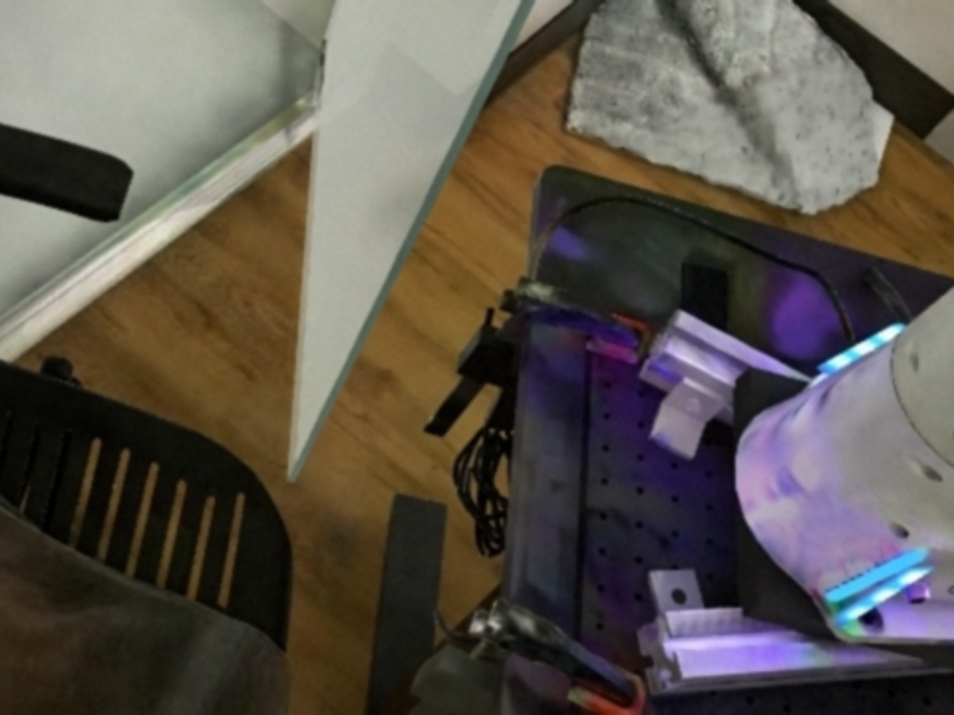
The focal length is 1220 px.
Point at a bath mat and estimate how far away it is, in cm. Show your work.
Location: (778, 147)
Edge pixels: (582, 34), (886, 139)
Size in the image = √((886 − 582)² + (139 − 34)²) = 322 px
Real size ≈ 61.1 cm
Depth = focal length × real size ÷ size in the image = 1220 × 61.1 ÷ 322 = 231.5 cm
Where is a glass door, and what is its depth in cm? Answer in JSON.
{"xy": [386, 134], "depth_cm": 130.4}
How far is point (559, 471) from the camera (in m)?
0.822
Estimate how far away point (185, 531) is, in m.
1.008
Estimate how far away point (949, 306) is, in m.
0.620
